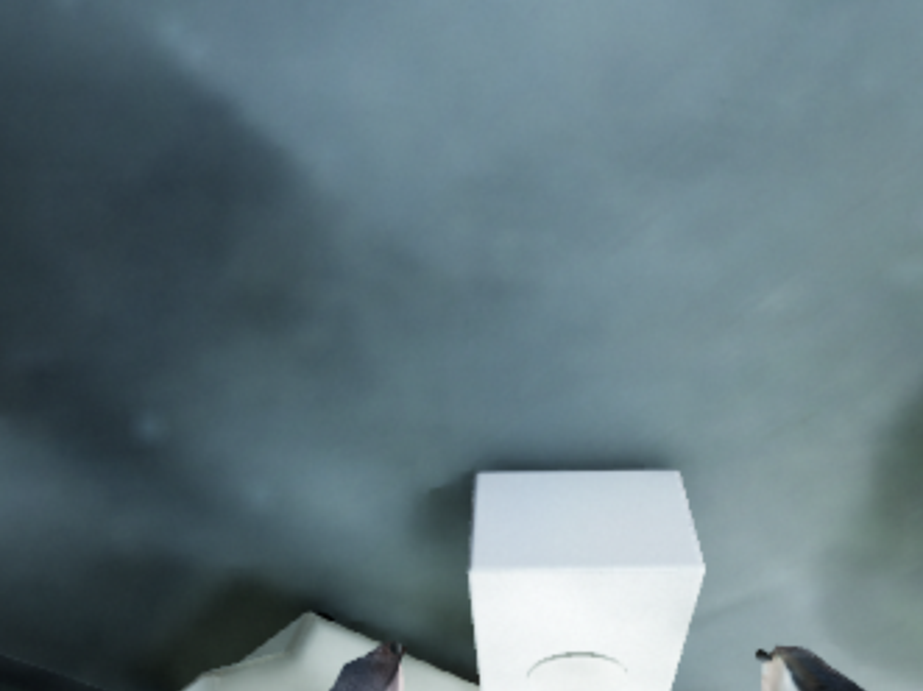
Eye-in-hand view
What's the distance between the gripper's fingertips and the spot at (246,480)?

7.0 cm

